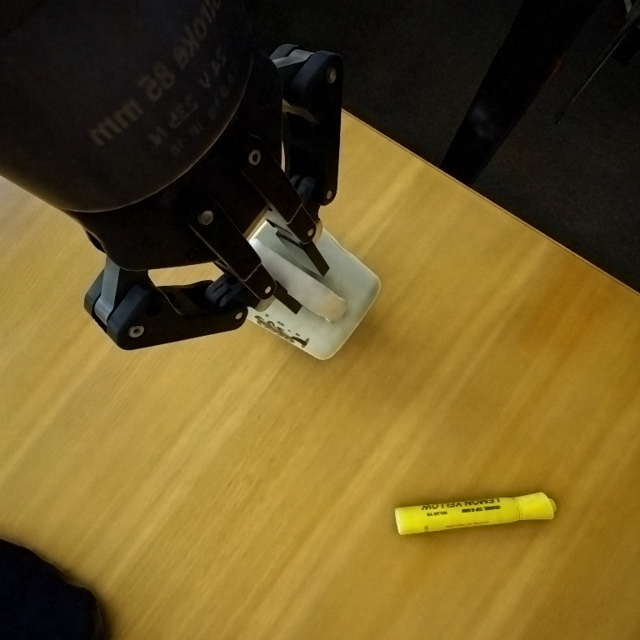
What distance is the yellow marker located at column 422, row 519 from the camera at, in inches?
Answer:
It's 9.9 inches away.
What distance is there between the spot at pixel column 379, row 206 and the yellow marker located at column 422, row 519, in inches?
Answer:
That's roughly 10.5 inches.
For this photo, is the spot at pixel column 379, row 206 or the spot at pixel column 623, row 242 closer to the camera?
Answer:
The spot at pixel column 379, row 206, I think.
Where along the depth axis is the spot at pixel column 453, row 294, counting from the camera, in inches?
Answer:
That's 11.6 inches.
So how far is the spot at pixel column 479, row 553 from the spot at pixel column 175, row 482, in inches?
Answer:
Looks like 10.1 inches.
The spot at pixel column 354, row 44 — depth, in inches?
Answer:
I'd estimate 46.2 inches.
